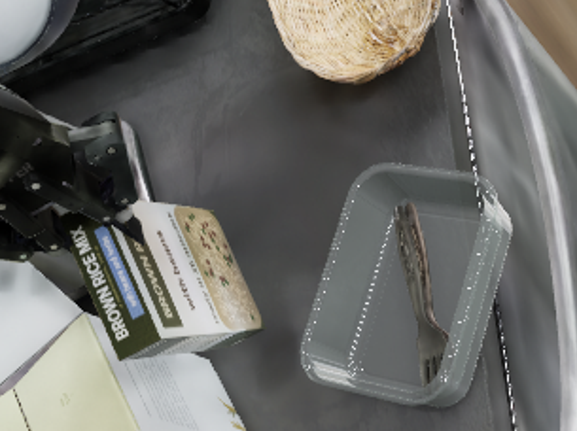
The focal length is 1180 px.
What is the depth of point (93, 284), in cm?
74.0
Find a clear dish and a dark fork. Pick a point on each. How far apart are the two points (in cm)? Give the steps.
Clear dish: pixel (360, 295), depth ~ 93.5 cm
Dark fork: pixel (407, 258), depth ~ 92.9 cm
Offset in the image plane ~ 4.8 cm
Depth offset = 93.5 - 92.9 = 0.6 cm
Straight-line distance = sqrt(offset in the image plane**2 + depth offset**2) = sqrt(4.8**2 + 0.6**2) = 4.8 cm
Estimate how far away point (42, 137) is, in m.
0.67
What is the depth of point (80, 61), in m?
1.17
